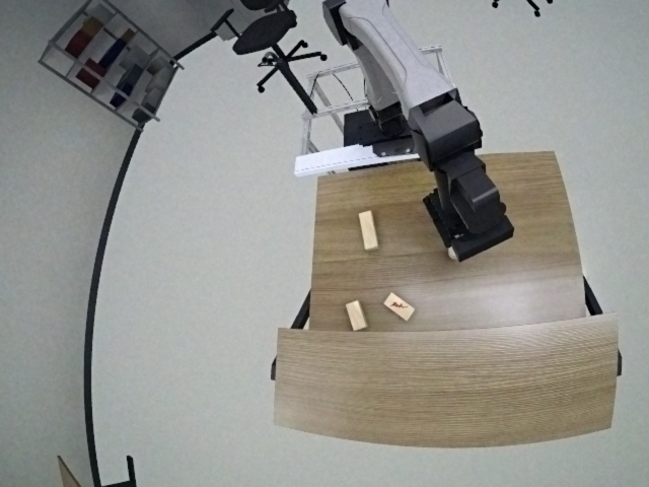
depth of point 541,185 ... 52.2 cm.
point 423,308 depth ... 56.7 cm.
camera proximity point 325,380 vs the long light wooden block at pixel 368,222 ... Point 325,380.
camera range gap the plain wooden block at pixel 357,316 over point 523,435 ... 29.7 cm.
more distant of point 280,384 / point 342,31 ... Point 280,384.
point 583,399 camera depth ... 28.1 cm.
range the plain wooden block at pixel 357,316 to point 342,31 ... 53.8 cm.
